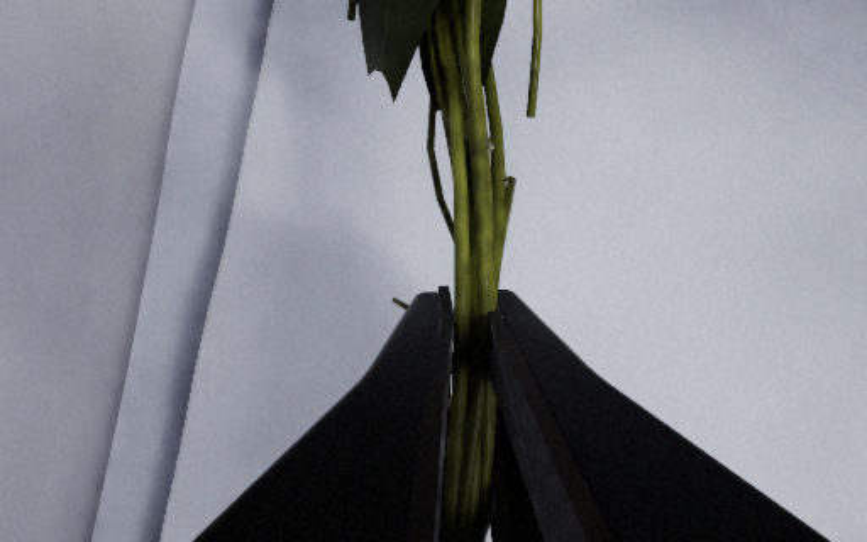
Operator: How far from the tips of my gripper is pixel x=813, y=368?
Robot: 5.5 inches.
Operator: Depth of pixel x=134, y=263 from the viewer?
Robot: 7.3 inches.
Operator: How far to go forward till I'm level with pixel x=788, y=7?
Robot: 5.1 inches.
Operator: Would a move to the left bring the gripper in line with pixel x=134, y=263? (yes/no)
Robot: Yes.
